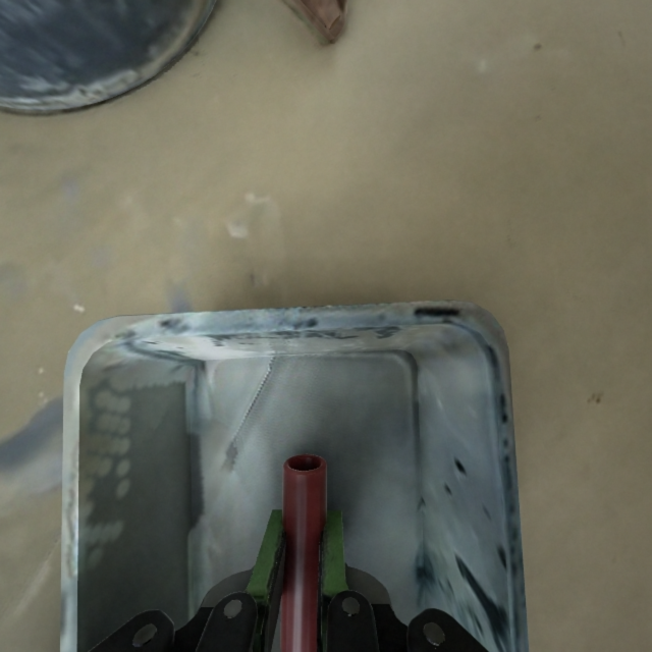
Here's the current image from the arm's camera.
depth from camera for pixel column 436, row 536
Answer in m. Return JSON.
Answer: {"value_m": 0.106}
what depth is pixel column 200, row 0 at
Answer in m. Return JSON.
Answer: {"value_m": 0.127}
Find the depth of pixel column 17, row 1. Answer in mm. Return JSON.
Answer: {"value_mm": 89}
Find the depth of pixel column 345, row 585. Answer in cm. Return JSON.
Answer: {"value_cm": 7.4}
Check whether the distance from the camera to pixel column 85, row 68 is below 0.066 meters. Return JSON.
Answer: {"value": false}
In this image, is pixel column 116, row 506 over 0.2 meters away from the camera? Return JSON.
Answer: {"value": false}
